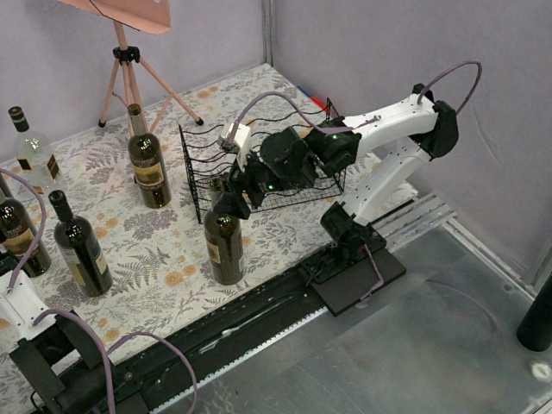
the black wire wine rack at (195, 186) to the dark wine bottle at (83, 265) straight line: 29cm
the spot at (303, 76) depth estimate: 173cm
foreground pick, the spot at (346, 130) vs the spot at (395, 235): The spot at (346, 130)
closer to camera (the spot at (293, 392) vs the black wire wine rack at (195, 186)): The spot at (293, 392)
